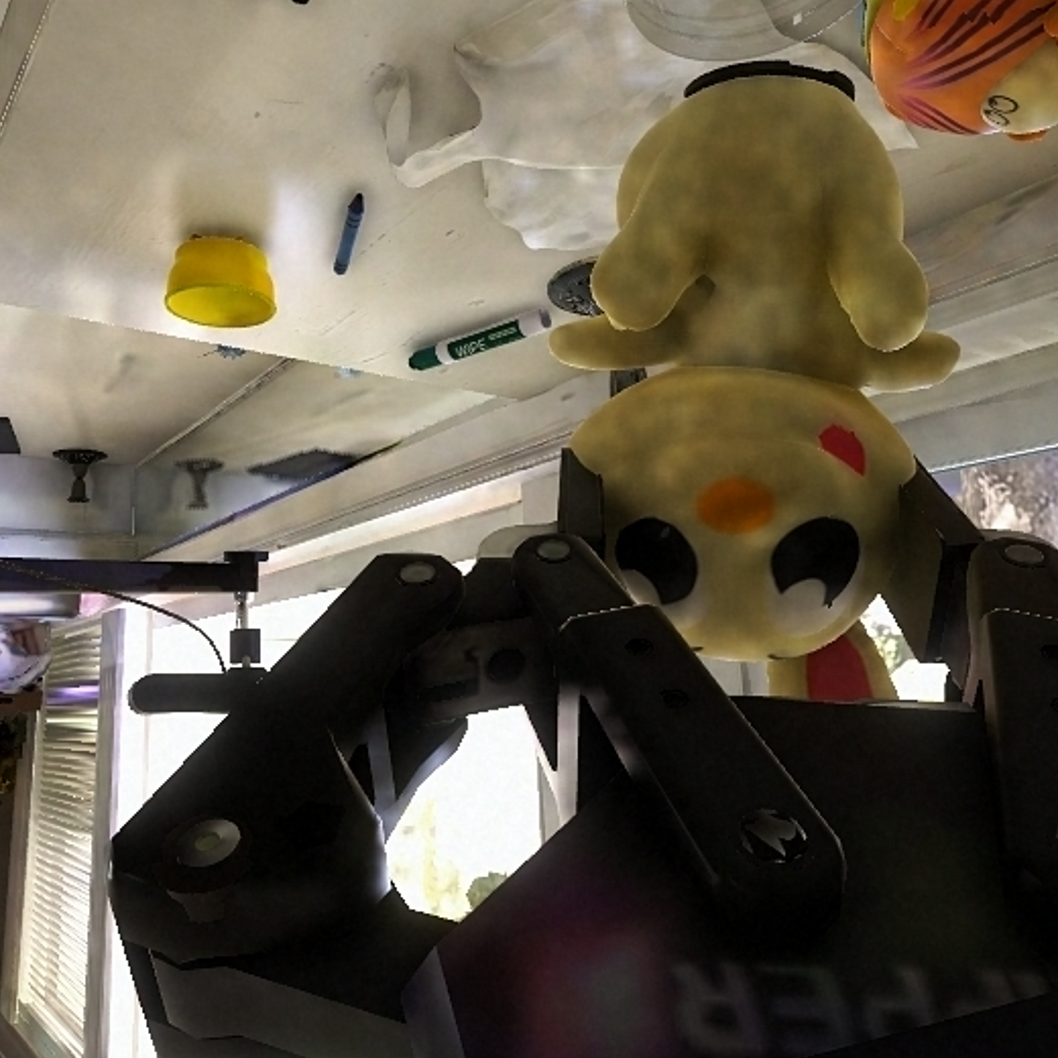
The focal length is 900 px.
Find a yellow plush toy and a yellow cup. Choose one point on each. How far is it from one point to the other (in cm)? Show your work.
Yellow plush toy: pixel (729, 491), depth ~ 13.1 cm
Yellow cup: pixel (224, 291), depth ~ 51.8 cm
Gap in the image plane ~ 23.0 cm
Depth gap = 51.8 - 13.1 = 38.7 cm
Distance = sqrt(gap in the image plane**2 + depth gap**2) = sqrt(23.0**2 + 38.7**2) = 45.0 cm
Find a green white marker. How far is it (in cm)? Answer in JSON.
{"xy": [523, 324], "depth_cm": 60.2}
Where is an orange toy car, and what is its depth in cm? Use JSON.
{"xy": [1056, 7], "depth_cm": 26.7}
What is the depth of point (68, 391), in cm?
135.5
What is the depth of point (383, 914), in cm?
8.1
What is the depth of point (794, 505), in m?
0.132
